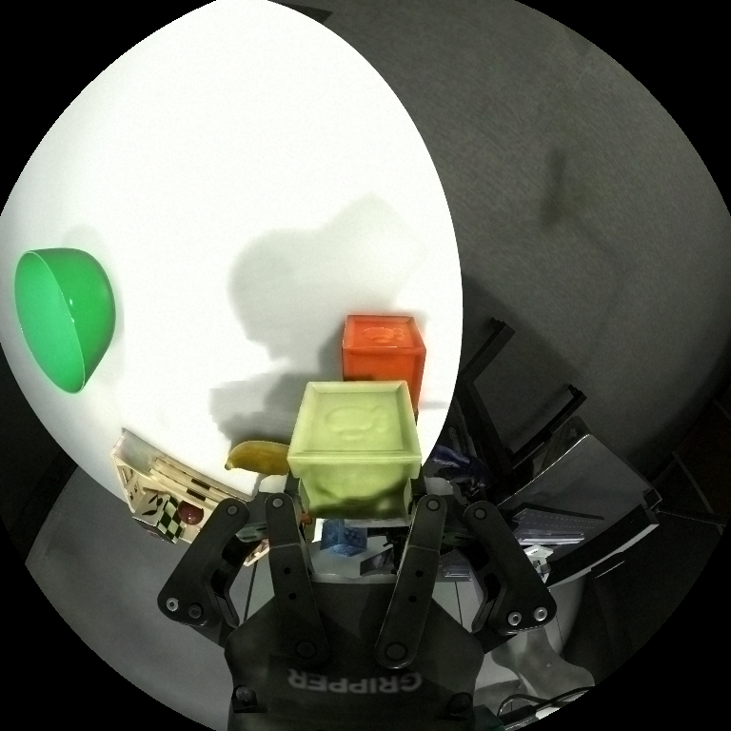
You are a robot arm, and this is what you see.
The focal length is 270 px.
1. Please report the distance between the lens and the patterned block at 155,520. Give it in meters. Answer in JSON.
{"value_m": 0.33}
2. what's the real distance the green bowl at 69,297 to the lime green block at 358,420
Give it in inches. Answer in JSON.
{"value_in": 9}
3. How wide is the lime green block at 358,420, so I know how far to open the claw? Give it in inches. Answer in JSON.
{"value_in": 2}
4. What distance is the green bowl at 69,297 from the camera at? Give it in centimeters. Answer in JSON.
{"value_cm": 12}
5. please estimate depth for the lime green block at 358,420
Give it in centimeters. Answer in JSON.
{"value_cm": 12}
